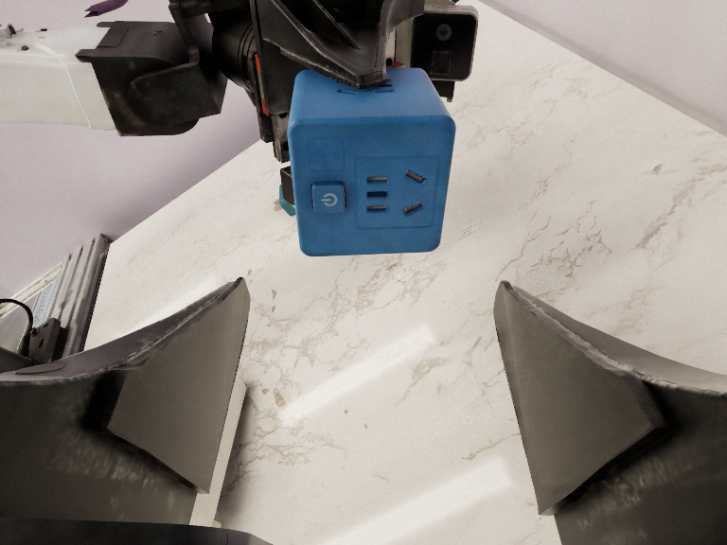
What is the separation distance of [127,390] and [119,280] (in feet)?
2.255

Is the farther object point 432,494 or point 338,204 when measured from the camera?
point 432,494

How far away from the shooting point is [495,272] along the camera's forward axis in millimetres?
359

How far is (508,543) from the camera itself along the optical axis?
0.252 meters

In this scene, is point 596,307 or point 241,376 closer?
point 596,307

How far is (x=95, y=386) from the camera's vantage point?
0.076 meters

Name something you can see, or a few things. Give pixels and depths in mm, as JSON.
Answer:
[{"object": "blue cube socket", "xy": [381, 206], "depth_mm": 179}]

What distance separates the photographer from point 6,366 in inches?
22.16

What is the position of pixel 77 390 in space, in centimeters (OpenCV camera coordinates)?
(-4.6, 1.9, 7.2)

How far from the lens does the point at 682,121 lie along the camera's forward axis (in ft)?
1.159

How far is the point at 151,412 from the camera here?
90 millimetres

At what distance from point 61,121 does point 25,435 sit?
336 millimetres

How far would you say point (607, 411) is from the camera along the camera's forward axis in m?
0.082

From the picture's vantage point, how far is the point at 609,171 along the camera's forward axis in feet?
1.183

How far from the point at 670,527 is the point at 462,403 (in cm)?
24.6

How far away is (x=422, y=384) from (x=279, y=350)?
0.512ft

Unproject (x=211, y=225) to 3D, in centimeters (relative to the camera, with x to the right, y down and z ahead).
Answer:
(-21.6, -6.7, 63.9)

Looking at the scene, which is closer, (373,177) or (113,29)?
(373,177)
